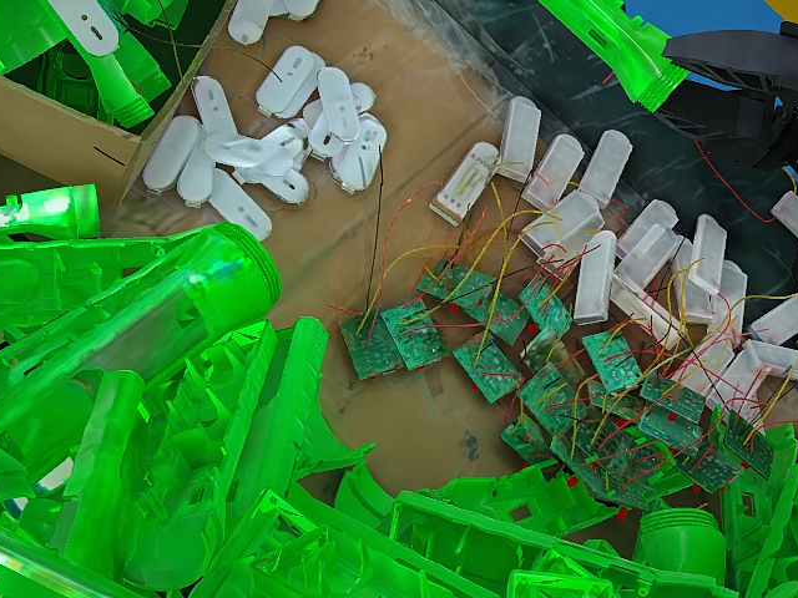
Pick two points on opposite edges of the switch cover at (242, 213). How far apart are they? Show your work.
True span ≈ 4.1 cm
Edge pixels: (213, 183), (265, 237)
Apparent span = √((265 − 213)² + (237 − 183)²) = 75 px
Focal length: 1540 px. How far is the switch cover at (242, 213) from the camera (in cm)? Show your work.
Distance = focal length × true span ÷ apparent span = 1540 × 4.1 ÷ 75 = 84.2 cm
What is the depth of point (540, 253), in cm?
88.5
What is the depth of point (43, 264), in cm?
77.4
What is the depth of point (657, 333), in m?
0.89
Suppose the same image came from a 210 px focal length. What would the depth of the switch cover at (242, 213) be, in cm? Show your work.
Distance = focal length × true span ÷ apparent span = 210 × 4.1 ÷ 75 = 11.5 cm
